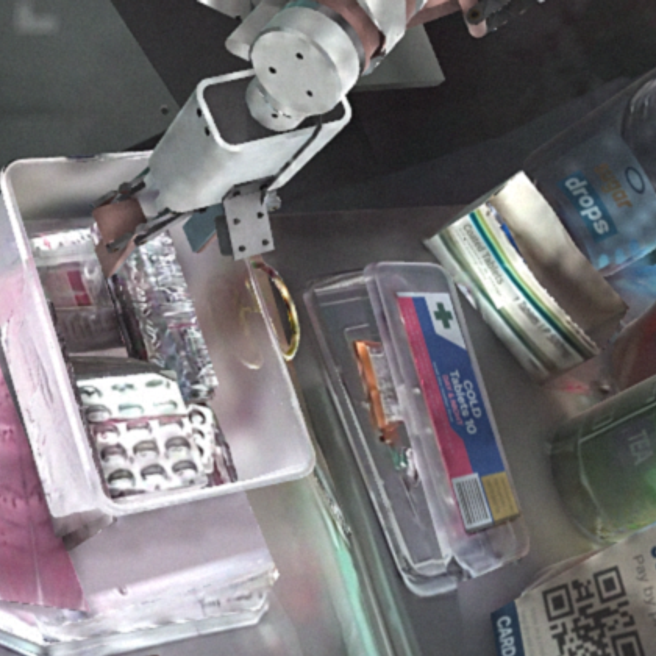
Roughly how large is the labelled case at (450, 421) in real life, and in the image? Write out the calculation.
True size ~ 23.6 cm
Edge pixels: (405, 262), (492, 570)
Size in pixels = sqrt((492 - 405)**2 + (570 - 262)**2) = 320 px
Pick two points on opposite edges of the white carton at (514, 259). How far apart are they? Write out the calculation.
True size ~ 15.0 cm
Edge pixels: (470, 203), (591, 358)
Size in pixels = sqrt((591 - 470)**2 + (358 - 203)**2) = 197 px
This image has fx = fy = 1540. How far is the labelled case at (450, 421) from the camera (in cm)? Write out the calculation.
Depth = focal length * true size / size in pixels = 1540 * 23.6 / 320 = 113.6 cm
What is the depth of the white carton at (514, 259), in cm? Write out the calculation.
Depth = focal length * true size / size in pixels = 1540 * 15.0 / 197 = 117.3 cm
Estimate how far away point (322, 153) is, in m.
2.259
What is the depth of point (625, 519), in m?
1.154
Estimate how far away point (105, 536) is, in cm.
97.1
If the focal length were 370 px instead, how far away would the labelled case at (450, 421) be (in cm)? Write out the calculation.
Depth = focal length * true size / size in pixels = 370 * 23.6 / 320 = 27.3 cm
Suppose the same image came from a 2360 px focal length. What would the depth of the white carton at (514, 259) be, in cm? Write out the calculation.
Depth = focal length * true size / size in pixels = 2360 * 15.0 / 197 = 179.7 cm
